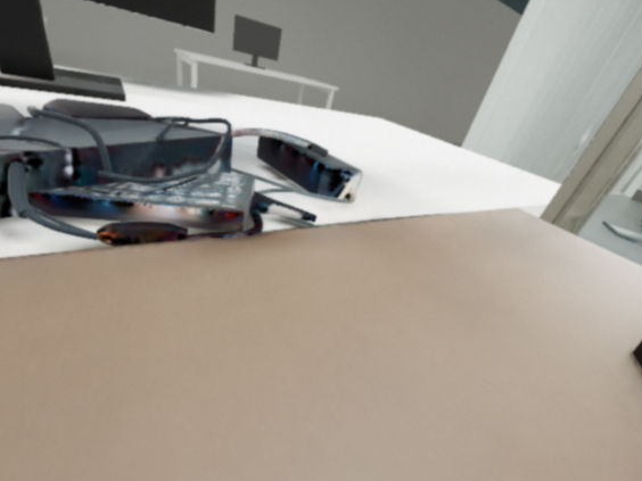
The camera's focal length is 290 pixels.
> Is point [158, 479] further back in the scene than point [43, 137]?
No
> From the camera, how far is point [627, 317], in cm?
22.2
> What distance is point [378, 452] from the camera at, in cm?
10.1
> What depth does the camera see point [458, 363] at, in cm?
14.4
